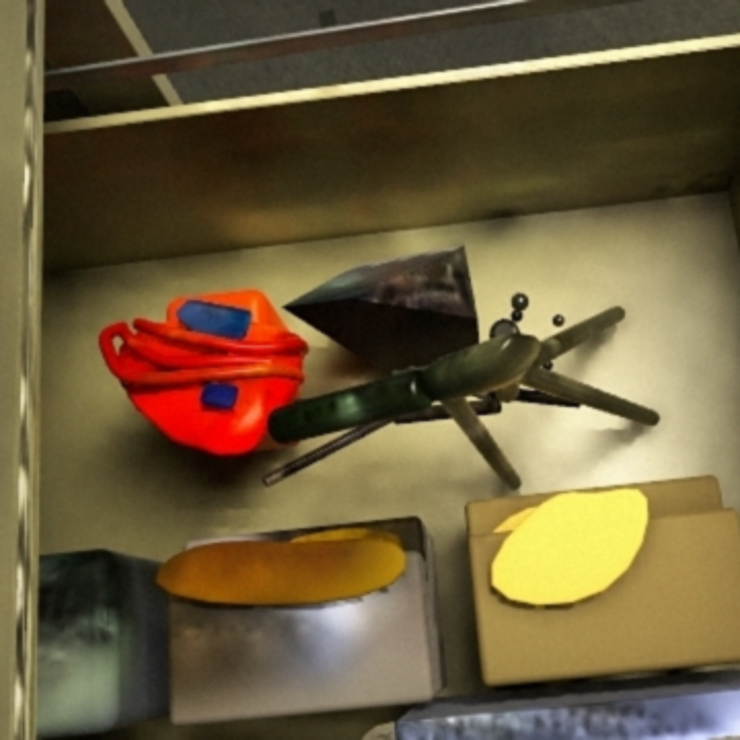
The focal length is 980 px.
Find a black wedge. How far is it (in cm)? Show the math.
Pixel: (356, 311)
Endpoints: (315, 328), (474, 299)
Apparent size = √((474 - 315)² + (328 - 299)²) = 162 px
True size ≈ 9.0 cm
Depth = focal length · true size / apparent size = 980 · 9.0 / 162 = 54.4 cm
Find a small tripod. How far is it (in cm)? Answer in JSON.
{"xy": [362, 405], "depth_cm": 39.3}
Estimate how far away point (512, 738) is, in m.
0.400
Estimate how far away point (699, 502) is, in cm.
48.4
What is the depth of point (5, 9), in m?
0.321
